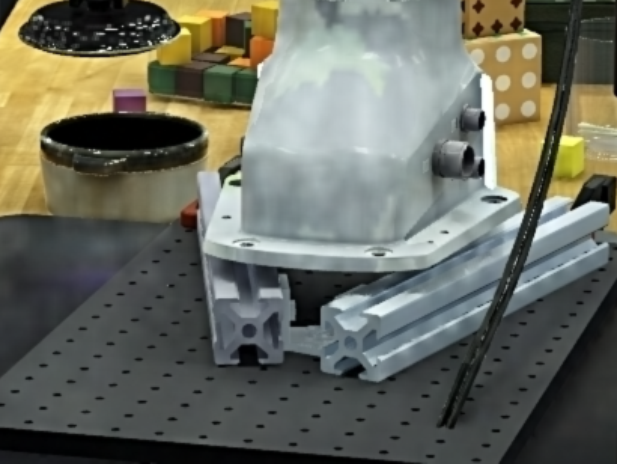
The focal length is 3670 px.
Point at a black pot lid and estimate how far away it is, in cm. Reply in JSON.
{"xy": [45, 32], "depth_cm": 277.1}
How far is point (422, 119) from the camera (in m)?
2.163
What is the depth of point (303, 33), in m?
2.202
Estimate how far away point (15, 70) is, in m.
3.148
